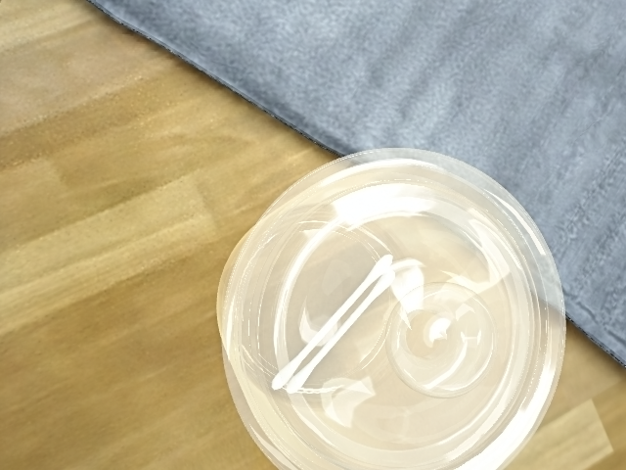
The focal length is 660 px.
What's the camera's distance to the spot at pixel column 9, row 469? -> 23.9 centimetres
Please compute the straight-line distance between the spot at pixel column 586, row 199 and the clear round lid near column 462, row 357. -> 17.2 centimetres
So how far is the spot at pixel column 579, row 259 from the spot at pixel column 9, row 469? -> 24.1 centimetres
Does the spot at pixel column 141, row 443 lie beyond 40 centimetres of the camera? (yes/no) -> no
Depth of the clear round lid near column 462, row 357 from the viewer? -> 14.5 centimetres
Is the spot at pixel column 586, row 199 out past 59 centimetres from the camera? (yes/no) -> no
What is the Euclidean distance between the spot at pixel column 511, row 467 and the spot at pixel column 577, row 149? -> 14.1 centimetres
